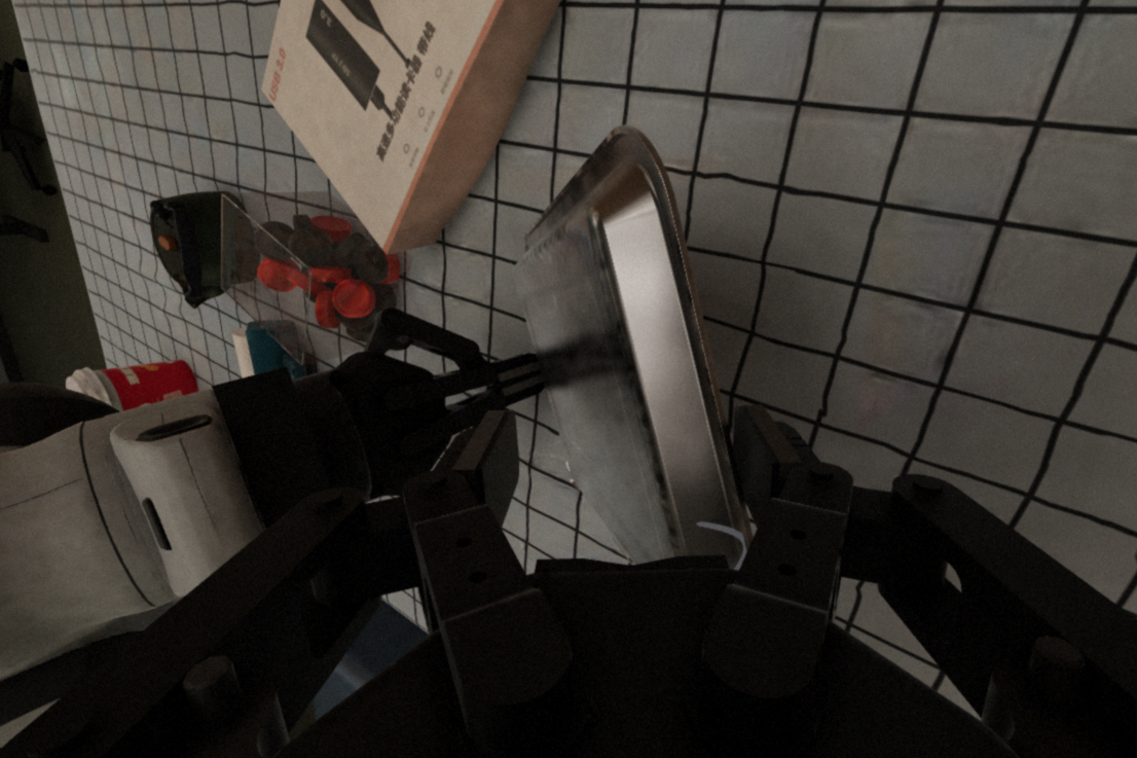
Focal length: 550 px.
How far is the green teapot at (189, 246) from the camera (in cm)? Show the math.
Real size: about 11.2 cm
Endpoints: (189, 193), (189, 305)
Size in the image = 305 - 193 = 112 px
Distance = focal length * real size / size in the image = 550 * 11.2 / 112 = 55.0 cm
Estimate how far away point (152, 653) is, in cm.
7.0
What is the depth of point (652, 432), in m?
0.15
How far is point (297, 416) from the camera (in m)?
0.22
